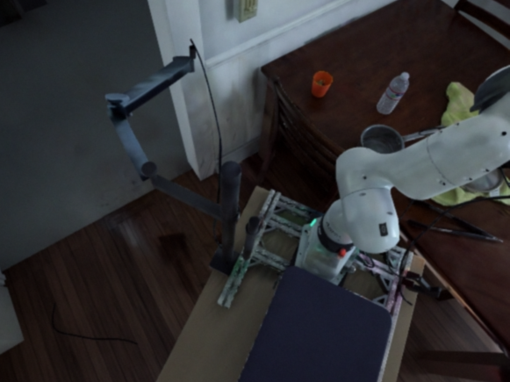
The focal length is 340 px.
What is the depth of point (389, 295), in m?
1.03
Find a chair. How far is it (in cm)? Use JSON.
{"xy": [309, 150], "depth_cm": 136.5}
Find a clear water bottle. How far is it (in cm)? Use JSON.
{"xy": [391, 92], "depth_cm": 126.7}
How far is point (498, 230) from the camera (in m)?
1.17
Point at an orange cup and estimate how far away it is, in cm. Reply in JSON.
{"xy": [325, 76], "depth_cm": 138.3}
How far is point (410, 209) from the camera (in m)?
1.20
